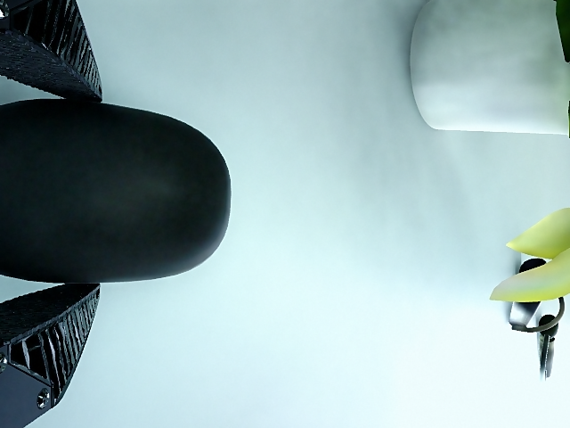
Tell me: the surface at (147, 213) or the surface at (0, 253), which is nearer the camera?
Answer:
The surface at (0, 253)
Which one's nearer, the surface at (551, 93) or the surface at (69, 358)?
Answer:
The surface at (69, 358)
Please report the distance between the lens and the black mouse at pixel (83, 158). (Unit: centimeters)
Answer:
16.5 cm
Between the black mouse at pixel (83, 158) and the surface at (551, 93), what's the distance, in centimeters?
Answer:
34.7 cm
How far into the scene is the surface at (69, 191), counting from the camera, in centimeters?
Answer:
16.0 cm
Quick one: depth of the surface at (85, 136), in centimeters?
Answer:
16.7 cm
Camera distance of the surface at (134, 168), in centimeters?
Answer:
17.9 cm
